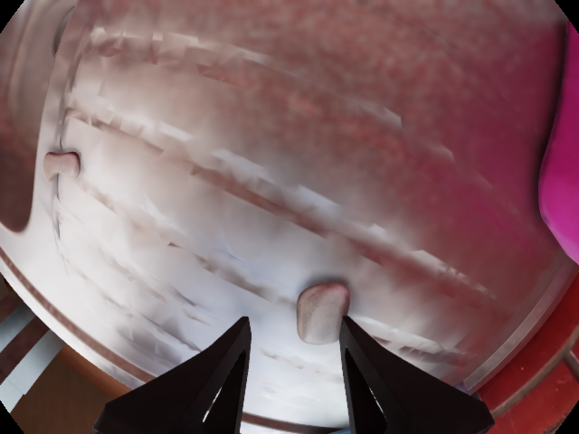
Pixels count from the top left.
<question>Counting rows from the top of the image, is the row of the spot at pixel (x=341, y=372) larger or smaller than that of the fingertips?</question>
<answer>larger</answer>
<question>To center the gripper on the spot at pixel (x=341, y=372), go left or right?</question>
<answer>right</answer>
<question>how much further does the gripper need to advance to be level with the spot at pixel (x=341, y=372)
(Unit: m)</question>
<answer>0.005 m</answer>
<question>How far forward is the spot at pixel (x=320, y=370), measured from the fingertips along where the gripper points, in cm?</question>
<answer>0.6 cm</answer>
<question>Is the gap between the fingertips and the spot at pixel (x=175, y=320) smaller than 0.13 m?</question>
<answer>yes</answer>
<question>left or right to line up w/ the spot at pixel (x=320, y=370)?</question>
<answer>right</answer>
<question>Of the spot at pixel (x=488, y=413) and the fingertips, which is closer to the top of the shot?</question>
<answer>the fingertips</answer>
